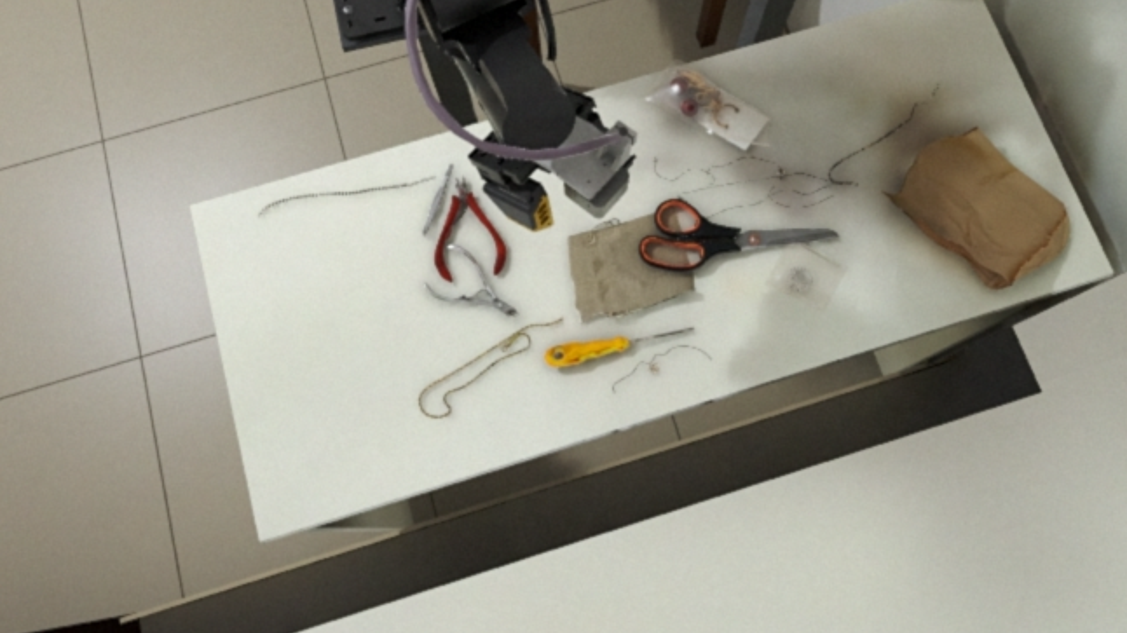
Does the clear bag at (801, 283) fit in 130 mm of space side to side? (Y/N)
Y.

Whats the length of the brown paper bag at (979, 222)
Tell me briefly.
I'd guess 176 mm.

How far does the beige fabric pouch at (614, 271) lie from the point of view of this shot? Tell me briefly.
I'd say 1041 mm.

